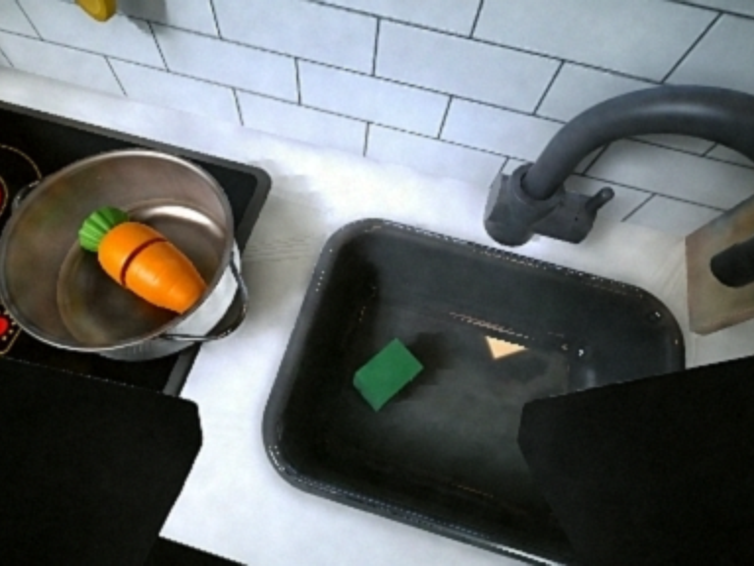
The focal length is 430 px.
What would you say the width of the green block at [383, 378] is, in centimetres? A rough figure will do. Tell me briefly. Measured across, the green block at [383, 378] comes to 3 cm.
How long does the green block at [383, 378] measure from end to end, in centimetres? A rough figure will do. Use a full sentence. Measured along its longest side, the green block at [383, 378] is about 4 cm.
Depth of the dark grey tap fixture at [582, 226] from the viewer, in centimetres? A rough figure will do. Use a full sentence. Seen from the camera, the dark grey tap fixture at [582, 226] lies at a depth of 27 cm.
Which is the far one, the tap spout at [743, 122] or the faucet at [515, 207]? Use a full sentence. Between the tap spout at [743, 122] and the faucet at [515, 207], the object deeper in the scene is the faucet.
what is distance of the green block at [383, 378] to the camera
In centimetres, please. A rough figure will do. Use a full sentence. The green block at [383, 378] is at a depth of 28 cm.
